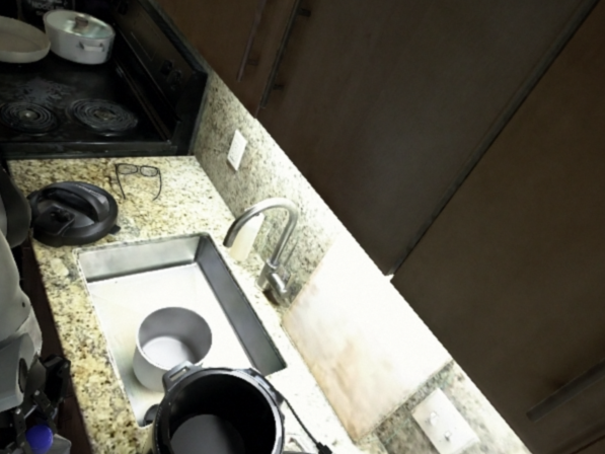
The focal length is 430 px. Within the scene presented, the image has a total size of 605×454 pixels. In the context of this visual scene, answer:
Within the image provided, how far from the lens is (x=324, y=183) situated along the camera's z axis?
2.287ft

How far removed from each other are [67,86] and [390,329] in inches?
57.46

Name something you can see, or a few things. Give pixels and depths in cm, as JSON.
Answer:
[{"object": "faucet", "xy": [268, 279], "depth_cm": 126.6}, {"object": "black cooker lid", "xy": [51, 221], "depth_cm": 113.2}, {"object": "frying pan", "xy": [33, 44], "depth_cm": 170.4}, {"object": "eyeglasses", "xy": [153, 172], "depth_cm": 150.6}]

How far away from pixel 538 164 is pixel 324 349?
0.79 metres

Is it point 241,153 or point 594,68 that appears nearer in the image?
point 594,68

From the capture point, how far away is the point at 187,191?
1523 mm

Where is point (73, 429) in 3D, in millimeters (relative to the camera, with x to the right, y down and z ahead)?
(-616, 544, 1173)

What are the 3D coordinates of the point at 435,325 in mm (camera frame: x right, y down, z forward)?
(172, 128, 562)

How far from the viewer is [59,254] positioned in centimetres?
114.0

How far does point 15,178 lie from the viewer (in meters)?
1.27

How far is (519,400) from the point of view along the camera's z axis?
48.6cm

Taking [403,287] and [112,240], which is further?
[112,240]

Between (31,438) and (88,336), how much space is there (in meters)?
0.49

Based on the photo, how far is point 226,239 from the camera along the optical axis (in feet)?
3.47

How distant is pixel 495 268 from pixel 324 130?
1.086ft

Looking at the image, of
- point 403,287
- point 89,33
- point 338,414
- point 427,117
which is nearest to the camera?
point 427,117

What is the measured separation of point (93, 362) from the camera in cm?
96.9

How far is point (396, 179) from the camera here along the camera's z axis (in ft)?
1.91
